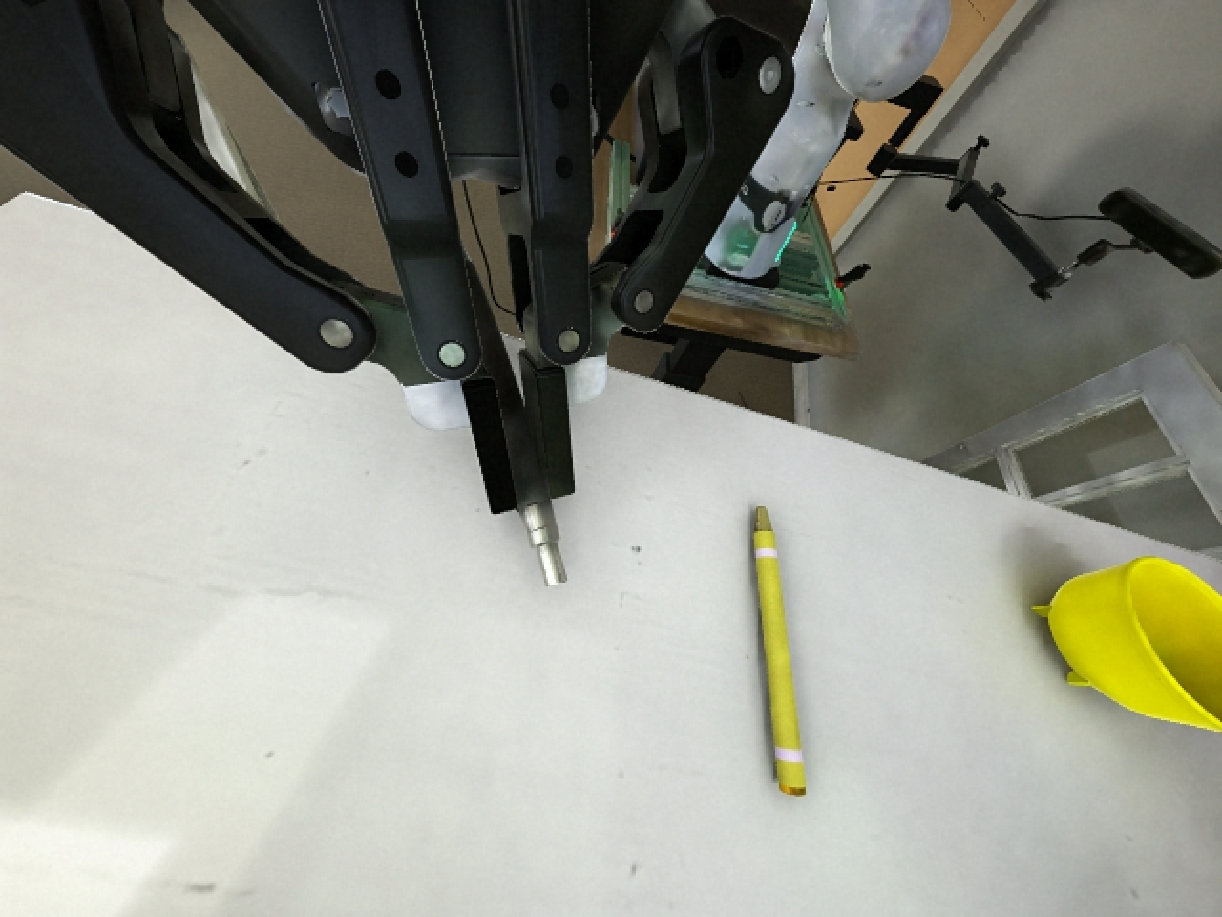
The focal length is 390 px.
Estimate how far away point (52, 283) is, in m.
0.142
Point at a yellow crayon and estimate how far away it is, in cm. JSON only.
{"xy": [787, 742], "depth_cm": 12.1}
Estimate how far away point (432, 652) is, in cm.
11.8
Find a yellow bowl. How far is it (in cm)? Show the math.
Position in the image: (1117, 633)
Endpoints: (1127, 561), (1127, 708)
Apparent span = 708 - 561 = 147 px
Actual span ~ 5.4 cm
Depth = focal length * actual span / apparent span = 390 * 5.4 / 147 = 14.3 cm
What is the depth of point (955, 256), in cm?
111.9
